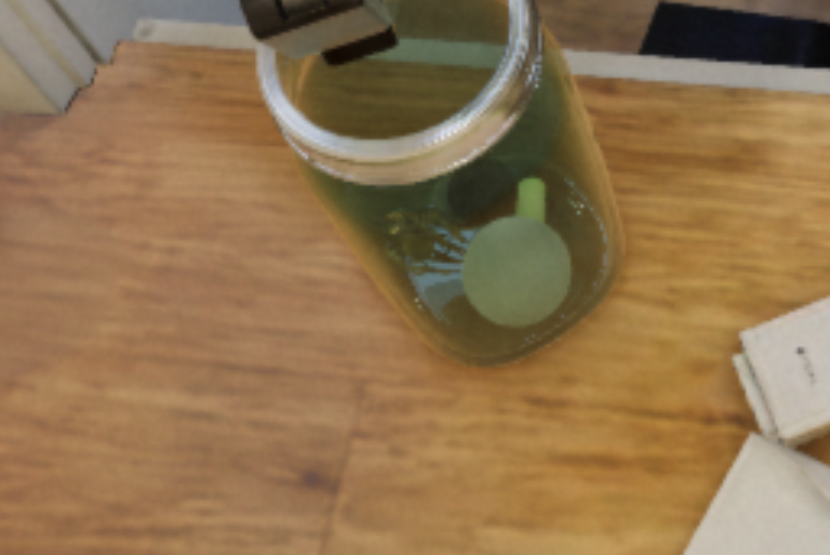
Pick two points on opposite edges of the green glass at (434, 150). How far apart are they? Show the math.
True size ≈ 8.8 cm
Opposite edges: (328, 211), (570, 73)
Apparent size = √((570 - 328)² + (211 - 73)²) = 279 px
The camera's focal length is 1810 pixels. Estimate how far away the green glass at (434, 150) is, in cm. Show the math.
Distance from the camera = focal length × true size / apparent size = 1810 × 8.8 / 279 = 57.1 cm
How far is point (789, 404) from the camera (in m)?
0.634
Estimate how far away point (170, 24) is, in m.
0.784
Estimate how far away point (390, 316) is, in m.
0.688
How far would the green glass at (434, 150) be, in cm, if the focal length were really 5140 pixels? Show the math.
Distance from the camera = focal length × true size / apparent size = 5140 × 8.8 / 279 = 162.1 cm
